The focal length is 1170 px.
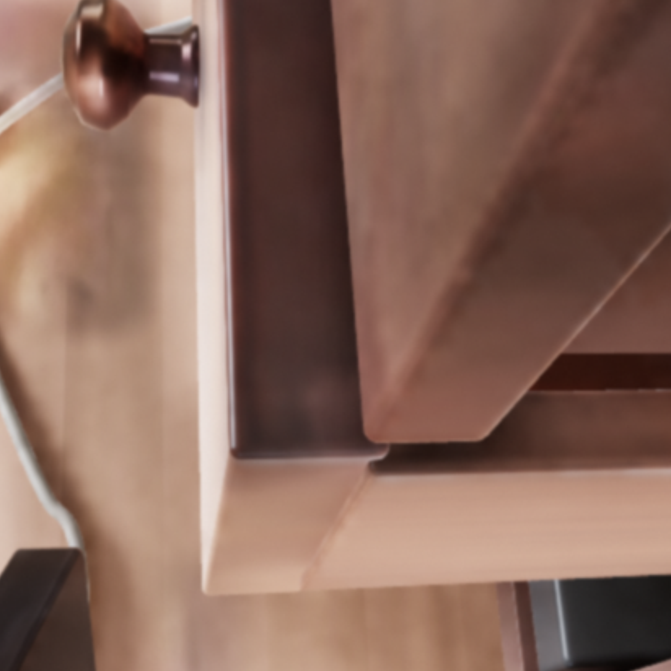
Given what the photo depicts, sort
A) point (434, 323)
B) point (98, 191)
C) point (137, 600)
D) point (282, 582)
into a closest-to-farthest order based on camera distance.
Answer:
point (434, 323)
point (282, 582)
point (137, 600)
point (98, 191)

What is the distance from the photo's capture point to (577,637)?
51.5 centimetres

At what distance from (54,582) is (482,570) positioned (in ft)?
0.380

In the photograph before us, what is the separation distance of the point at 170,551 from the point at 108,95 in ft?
1.590

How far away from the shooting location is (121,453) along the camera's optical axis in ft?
2.245

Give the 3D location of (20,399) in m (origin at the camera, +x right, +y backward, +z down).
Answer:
(-0.183, -0.687, 0.037)

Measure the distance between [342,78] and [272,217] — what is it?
2.0 centimetres

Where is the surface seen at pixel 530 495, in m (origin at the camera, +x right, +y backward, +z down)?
(0.028, -0.165, 0.023)

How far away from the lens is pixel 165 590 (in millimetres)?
657

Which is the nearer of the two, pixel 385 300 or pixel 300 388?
pixel 385 300

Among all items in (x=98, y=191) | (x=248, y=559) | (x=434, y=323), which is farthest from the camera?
(x=98, y=191)

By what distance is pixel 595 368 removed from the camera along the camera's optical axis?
0.243 meters

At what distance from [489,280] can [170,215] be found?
2.181ft

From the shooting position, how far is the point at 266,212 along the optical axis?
15.8 cm

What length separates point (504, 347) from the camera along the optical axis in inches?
4.50

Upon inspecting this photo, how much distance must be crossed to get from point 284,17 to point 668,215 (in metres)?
0.094

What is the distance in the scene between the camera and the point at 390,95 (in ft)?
0.415

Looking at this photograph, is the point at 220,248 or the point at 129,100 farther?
the point at 129,100

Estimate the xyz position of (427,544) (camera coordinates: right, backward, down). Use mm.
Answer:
(15, -192, 35)

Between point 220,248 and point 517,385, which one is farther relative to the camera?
point 220,248

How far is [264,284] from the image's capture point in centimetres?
15.4

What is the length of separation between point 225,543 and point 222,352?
1.71 inches

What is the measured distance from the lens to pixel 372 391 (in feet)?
0.446
